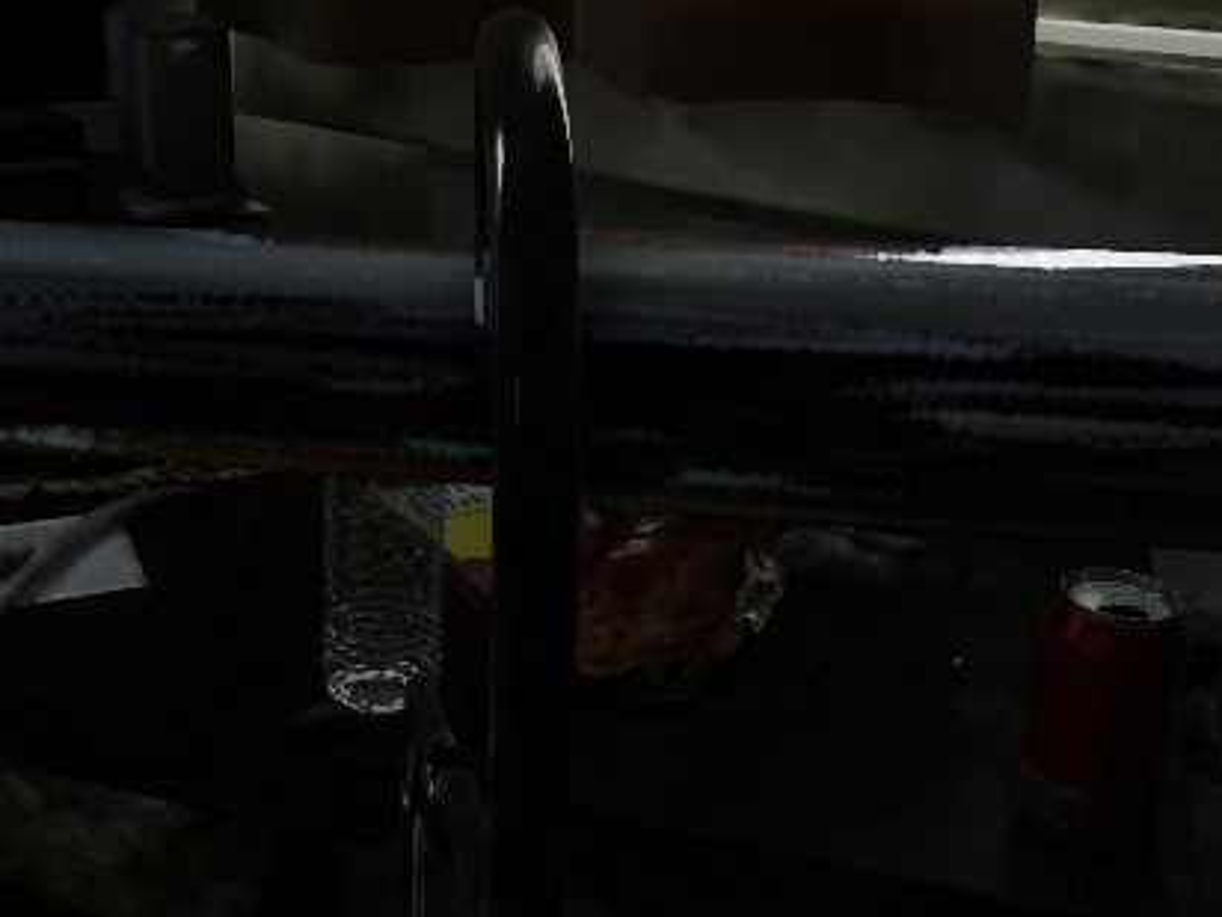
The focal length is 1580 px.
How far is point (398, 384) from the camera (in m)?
0.123
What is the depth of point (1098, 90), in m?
1.205
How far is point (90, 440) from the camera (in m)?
0.130
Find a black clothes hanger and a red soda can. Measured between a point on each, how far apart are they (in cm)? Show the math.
Black clothes hanger: at (535, 603), depth ≈ 10.8 cm
Red soda can: at (1066, 752), depth ≈ 74.7 cm
Difference in the image plane ≈ 33.3 cm
Depth difference = 74.7 - 10.8 = 63.9 cm
Straight-line distance = sqrt(difference in the image plane^2 + depth difference^2) = sqrt(33.3^2 + 63.9^2) = 72.1 cm
